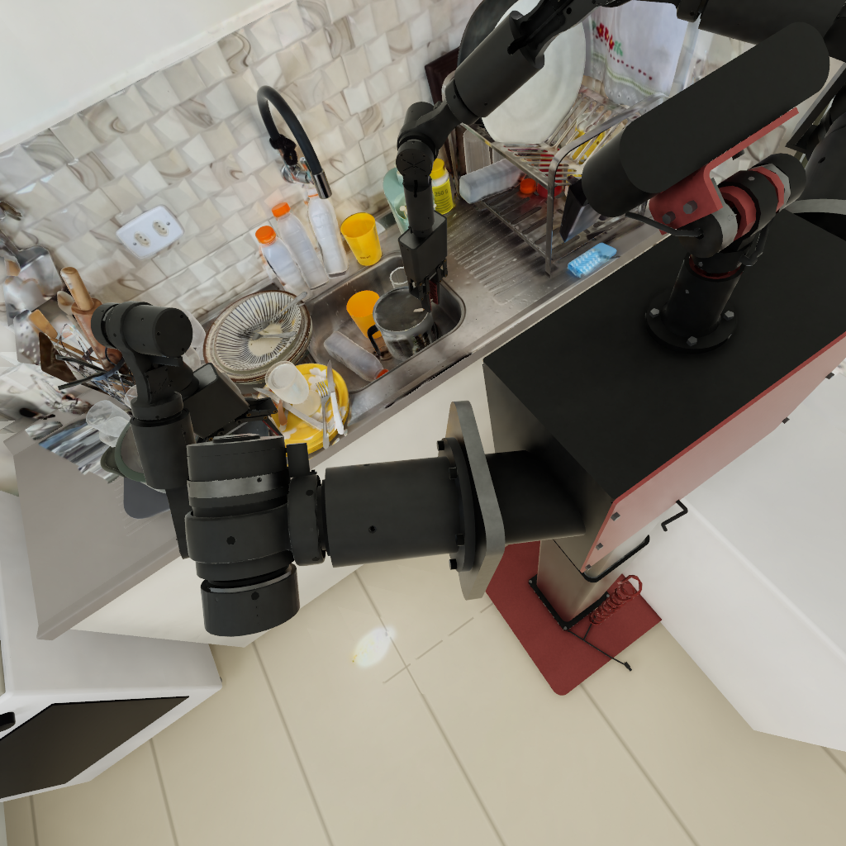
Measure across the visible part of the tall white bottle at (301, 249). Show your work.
Physical span ≈ 19.0 cm
Edges: (283, 214), (319, 285)
Apparent span = sqrt((319 - 283)^2 + (285 - 214)^2) = 80 px
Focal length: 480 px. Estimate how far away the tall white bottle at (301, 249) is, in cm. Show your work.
Depth = focal length * physical span / apparent span = 480 * 19.0 / 80 = 114.0 cm
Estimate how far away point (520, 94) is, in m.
1.039
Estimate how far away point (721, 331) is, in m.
0.386
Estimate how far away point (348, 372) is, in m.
1.291
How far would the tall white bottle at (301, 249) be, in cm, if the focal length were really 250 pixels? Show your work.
Depth = focal length * physical span / apparent span = 250 * 19.0 / 80 = 59.4 cm
